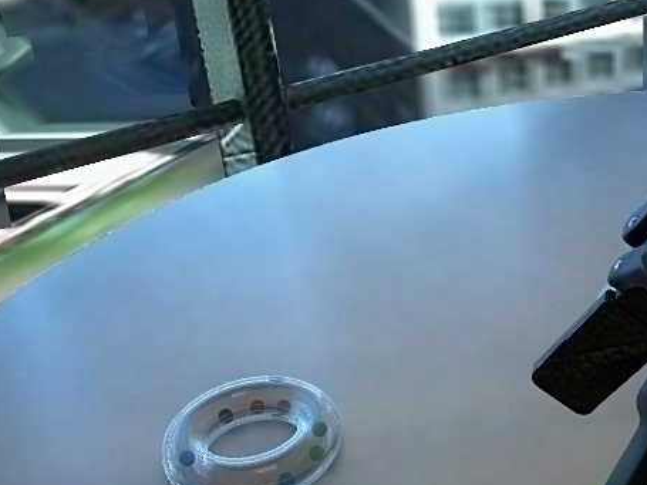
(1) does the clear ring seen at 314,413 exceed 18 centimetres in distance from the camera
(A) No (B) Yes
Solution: B
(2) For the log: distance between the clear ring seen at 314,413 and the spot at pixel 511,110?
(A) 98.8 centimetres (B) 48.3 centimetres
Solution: B
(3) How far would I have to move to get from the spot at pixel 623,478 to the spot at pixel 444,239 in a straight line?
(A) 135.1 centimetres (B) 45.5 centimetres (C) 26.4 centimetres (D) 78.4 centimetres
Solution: B
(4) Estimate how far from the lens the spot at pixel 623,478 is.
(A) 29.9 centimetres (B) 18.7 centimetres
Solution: B
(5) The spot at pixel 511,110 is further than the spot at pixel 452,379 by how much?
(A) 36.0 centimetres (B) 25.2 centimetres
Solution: A
